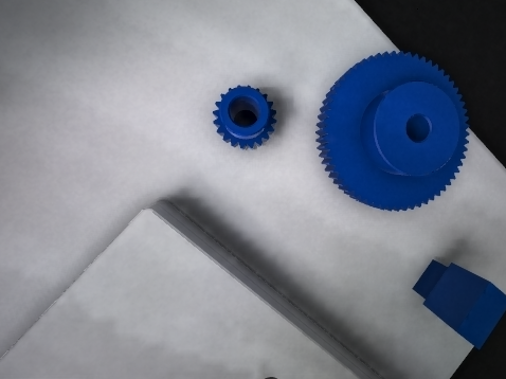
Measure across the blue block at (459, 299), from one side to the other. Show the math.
Physical size ≈ 2.1 cm
Edges: (443, 320), (478, 275)
Apparent size = √((478 - 443)² + (320 - 275)²) = 57 px
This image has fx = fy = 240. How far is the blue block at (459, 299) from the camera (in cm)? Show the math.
Depth = focal length × physical size / apparent size = 240 × 2.1 / 57 = 8.8 cm
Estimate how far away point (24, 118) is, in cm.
8.2
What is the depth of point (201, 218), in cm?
9.2
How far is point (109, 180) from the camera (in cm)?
8.7
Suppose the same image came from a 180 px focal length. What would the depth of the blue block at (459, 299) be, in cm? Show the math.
Depth = focal length × physical size / apparent size = 180 × 2.1 / 57 = 6.6 cm
